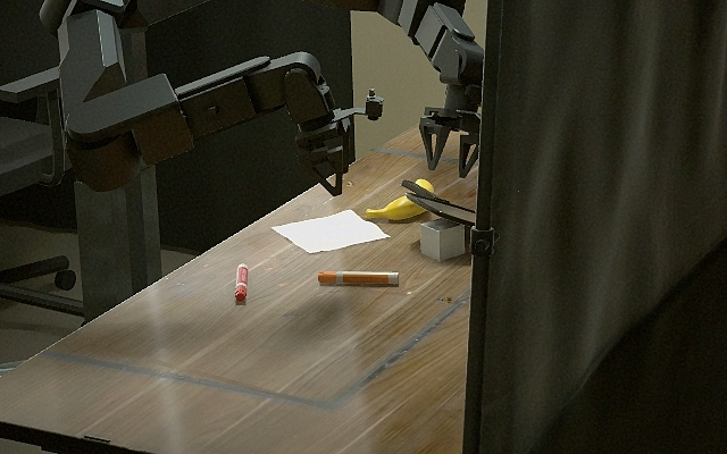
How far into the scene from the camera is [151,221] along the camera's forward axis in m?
4.110

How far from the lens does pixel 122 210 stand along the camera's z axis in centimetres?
402.4

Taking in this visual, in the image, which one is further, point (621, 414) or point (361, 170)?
point (361, 170)

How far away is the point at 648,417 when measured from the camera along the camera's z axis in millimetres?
3557

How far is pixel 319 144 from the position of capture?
11.681 feet

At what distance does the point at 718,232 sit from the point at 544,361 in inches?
30.32

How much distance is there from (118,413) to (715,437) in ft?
3.862

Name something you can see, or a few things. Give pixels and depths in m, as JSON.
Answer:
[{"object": "yellow banana", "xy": [397, 212], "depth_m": 3.842}, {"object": "orange marker", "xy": [372, 277], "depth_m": 3.574}, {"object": "white sheet", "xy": [356, 232], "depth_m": 3.806}, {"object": "black hand mirror", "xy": [423, 194], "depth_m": 3.829}, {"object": "small white cube block", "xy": [446, 242], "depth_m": 3.667}]

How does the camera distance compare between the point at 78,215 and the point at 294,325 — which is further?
the point at 78,215

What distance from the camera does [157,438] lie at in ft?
10.081

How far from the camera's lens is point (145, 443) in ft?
10.041

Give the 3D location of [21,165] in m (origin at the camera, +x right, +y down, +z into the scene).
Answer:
(-0.811, -0.147, 5.477)

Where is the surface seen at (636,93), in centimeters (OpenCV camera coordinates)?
(38.0, -18.6, 321.9)

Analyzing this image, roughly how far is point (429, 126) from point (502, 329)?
3.146 feet

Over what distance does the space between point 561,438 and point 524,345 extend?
10.91 inches

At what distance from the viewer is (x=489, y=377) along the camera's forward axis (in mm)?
2875

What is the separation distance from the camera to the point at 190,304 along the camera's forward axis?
11.569 feet

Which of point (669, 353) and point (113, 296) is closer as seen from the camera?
point (669, 353)
